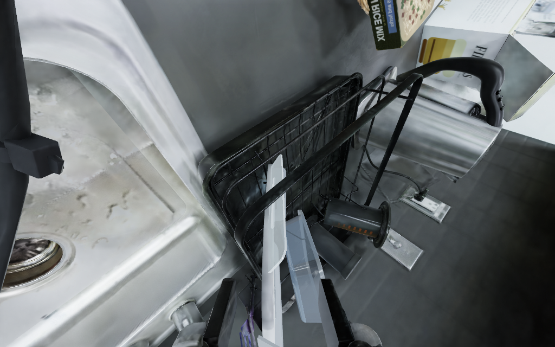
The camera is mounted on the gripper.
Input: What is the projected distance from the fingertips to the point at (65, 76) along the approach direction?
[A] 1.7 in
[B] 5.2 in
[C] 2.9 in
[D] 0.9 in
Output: B
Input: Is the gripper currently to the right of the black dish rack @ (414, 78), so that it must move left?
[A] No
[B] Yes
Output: A
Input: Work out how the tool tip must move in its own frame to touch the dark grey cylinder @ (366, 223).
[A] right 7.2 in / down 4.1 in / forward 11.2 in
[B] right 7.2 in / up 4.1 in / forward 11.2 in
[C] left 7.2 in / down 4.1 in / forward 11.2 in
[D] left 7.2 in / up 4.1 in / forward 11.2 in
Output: A
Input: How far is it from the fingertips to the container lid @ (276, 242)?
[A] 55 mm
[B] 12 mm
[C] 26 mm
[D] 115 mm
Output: C
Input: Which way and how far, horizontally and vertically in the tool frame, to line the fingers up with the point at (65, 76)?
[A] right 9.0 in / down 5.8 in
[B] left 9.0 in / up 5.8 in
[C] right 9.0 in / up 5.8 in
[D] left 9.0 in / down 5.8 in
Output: B
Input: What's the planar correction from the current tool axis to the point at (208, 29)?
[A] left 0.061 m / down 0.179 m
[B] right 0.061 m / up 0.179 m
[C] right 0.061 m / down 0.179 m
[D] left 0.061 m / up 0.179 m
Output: D
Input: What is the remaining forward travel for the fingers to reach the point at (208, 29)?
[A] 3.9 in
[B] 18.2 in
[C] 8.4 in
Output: A
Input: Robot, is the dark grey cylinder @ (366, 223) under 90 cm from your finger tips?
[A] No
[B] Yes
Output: B
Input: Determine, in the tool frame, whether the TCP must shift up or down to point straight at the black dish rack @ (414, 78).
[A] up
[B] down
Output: A
